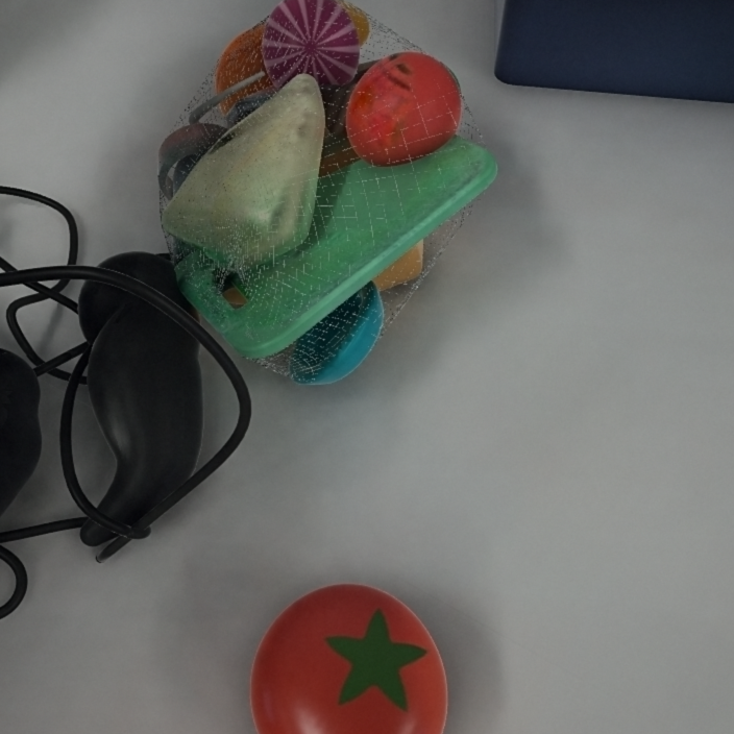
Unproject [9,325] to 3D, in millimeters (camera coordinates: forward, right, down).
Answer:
(324, -151, -17)

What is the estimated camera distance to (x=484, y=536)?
0.951 ft

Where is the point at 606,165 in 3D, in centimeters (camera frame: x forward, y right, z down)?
(42.0, 13.2, -11.2)

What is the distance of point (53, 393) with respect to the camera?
0.323 m

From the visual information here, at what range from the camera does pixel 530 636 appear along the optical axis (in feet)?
0.880

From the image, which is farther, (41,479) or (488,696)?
(41,479)

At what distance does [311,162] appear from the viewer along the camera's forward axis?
298mm

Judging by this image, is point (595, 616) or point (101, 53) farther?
point (101, 53)

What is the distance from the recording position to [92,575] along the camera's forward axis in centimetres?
27.7

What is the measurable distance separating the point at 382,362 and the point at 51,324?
0.493ft

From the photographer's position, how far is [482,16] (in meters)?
0.508

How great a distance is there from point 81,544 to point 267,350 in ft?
0.338

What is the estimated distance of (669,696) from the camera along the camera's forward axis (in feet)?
0.845

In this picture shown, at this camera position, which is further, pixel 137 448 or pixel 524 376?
pixel 524 376

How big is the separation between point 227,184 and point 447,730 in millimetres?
212

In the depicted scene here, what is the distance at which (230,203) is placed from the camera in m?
0.292

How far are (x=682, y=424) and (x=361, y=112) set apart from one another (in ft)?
0.611
